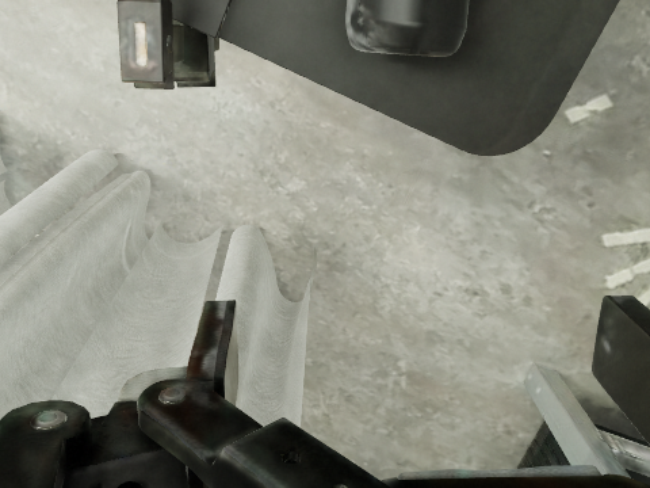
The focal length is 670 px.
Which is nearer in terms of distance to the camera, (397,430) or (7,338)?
(7,338)

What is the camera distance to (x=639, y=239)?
4.102 ft

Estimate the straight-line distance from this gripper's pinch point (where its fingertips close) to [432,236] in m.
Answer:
1.083

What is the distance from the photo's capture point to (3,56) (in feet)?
3.680

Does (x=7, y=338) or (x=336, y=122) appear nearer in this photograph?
(x=7, y=338)

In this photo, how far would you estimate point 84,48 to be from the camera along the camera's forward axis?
3.676 feet

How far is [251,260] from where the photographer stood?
3.340ft

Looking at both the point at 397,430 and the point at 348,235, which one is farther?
the point at 397,430

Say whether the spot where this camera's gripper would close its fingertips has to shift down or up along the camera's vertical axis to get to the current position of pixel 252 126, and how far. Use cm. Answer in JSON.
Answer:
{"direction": "up", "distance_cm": 22.2}

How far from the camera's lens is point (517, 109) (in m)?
0.330

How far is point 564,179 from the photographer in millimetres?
1211

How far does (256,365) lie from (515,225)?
0.563 m

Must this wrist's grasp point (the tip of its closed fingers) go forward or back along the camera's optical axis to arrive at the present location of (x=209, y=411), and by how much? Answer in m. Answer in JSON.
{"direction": "back", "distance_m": 0.066}

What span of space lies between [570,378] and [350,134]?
661 mm

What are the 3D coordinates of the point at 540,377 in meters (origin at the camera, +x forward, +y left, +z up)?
(1.283, -0.411, -0.254)

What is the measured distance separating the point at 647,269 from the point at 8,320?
43.75 inches

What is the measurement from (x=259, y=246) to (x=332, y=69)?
0.811 meters

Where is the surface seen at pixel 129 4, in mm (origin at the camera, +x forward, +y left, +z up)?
(262, 77, 94)

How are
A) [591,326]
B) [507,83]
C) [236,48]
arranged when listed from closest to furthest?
[507,83]
[236,48]
[591,326]

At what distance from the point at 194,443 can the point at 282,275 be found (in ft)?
3.813

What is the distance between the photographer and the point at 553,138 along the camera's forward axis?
118.7 cm

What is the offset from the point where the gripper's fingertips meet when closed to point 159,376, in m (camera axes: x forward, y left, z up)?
(-0.046, 0.052, -0.007)

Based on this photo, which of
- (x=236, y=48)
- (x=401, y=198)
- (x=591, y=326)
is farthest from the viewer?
(x=591, y=326)

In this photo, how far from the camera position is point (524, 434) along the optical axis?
1381 mm

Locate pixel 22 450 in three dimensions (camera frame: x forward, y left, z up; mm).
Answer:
(97, 44, -30)

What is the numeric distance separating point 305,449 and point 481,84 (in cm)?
26.8

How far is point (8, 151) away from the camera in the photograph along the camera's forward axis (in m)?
1.173
